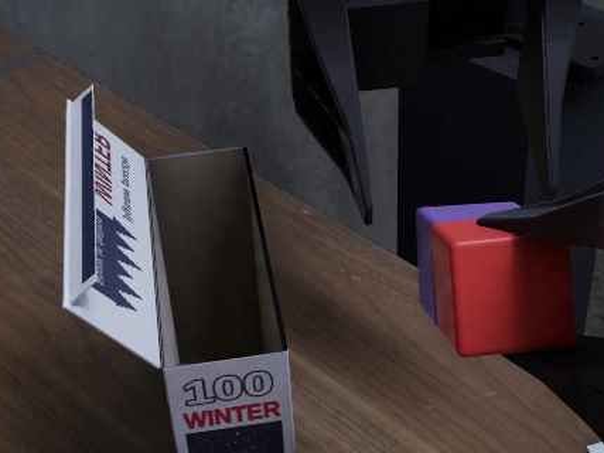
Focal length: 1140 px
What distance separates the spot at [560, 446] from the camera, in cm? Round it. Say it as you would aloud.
Sixty-two centimetres
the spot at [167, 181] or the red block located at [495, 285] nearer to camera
The red block located at [495, 285]
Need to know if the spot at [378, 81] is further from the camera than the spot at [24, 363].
Nope
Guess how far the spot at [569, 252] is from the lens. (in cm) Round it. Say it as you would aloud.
Thirty-nine centimetres
